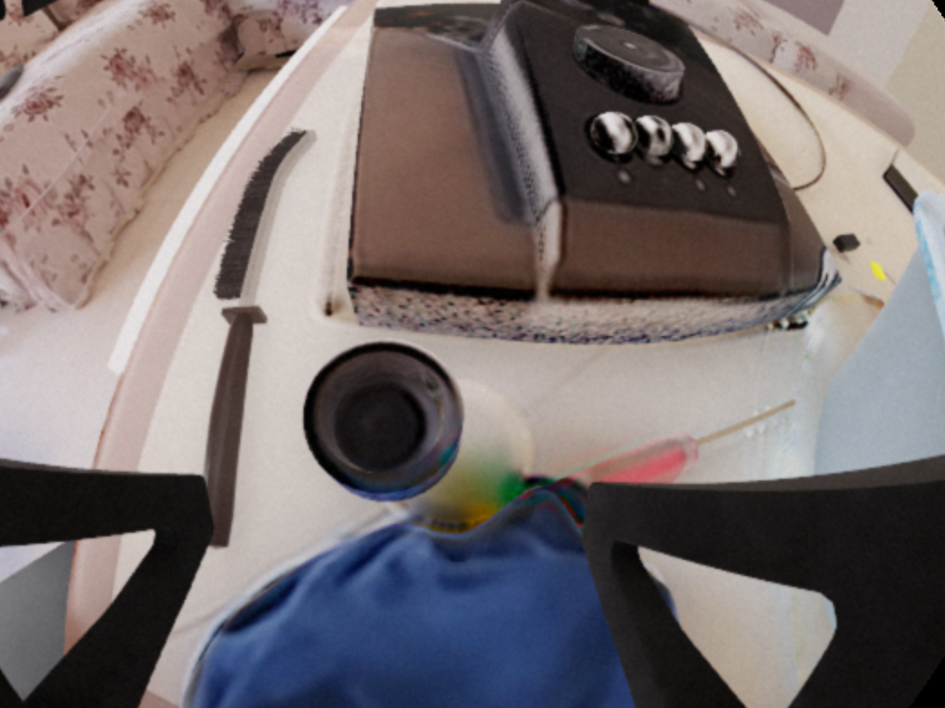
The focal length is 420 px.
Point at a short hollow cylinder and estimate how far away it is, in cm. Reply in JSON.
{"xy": [383, 425], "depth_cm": 14.4}
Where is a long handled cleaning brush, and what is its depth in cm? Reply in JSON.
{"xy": [264, 186], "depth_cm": 20.0}
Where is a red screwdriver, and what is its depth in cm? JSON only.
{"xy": [647, 457], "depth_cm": 12.8}
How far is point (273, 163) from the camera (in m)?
0.209
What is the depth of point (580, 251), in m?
0.134
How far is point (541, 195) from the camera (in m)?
0.142
